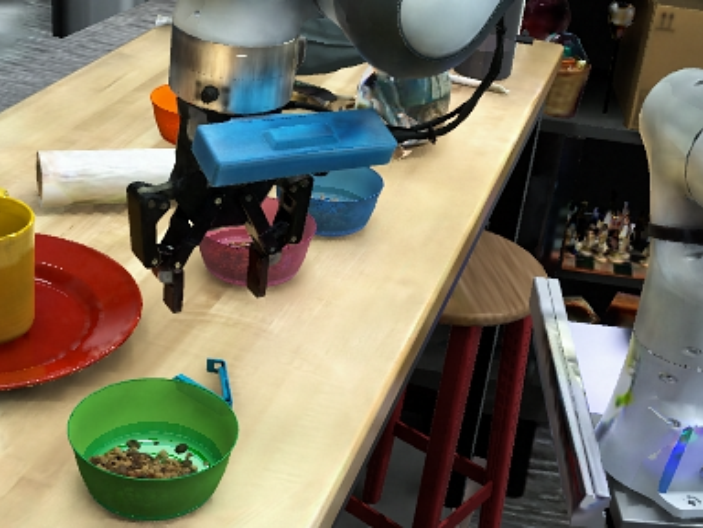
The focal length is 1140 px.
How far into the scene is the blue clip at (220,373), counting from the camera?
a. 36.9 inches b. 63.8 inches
a
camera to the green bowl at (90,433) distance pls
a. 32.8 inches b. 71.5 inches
a
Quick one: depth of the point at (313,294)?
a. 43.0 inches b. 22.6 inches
a
